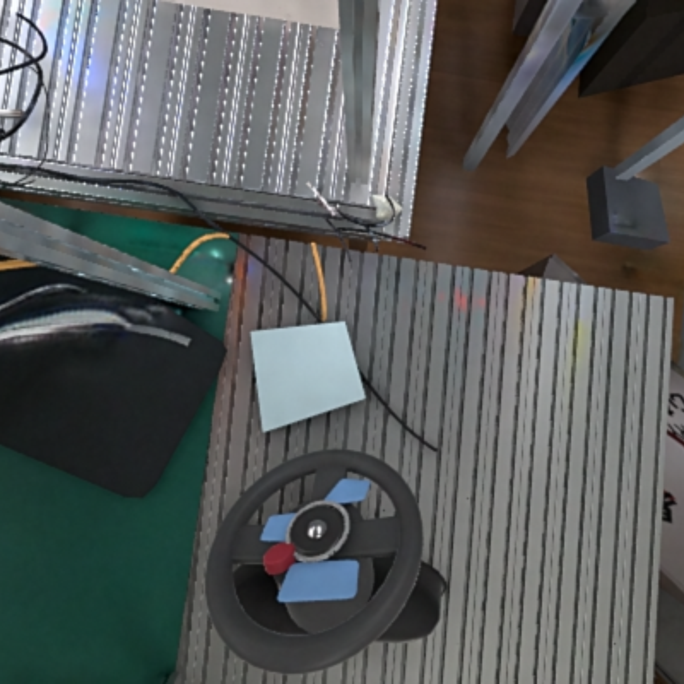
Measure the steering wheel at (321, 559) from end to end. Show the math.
True size: about 24.1 cm
Edge pixels: (205, 595), (422, 528)
Size in the image = sqrt((422 - 205)^2 + (595 - 528)^2) = 227 px
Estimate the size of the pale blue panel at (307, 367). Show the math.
True size: about 15.0 cm
Edge pixels: (256, 382), (353, 355)
Size in the image = sqrt((353 - 256)^2 + (382 - 355)^2) = 101 px
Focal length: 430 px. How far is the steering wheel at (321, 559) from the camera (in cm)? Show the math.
Distance = focal length * true size / size in the image = 430 * 24.1 / 227 = 45.7 cm
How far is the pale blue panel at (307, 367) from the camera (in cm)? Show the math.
Distance = focal length * true size / size in the image = 430 * 15.0 / 101 = 63.9 cm
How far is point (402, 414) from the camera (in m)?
0.69
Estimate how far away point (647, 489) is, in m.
0.70
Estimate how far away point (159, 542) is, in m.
0.65
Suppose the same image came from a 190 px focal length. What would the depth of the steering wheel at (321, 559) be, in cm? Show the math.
Distance = focal length * true size / size in the image = 190 * 24.1 / 227 = 20.2 cm
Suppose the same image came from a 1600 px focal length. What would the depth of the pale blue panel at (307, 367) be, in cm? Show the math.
Distance = focal length * true size / size in the image = 1600 * 15.0 / 101 = 237.6 cm
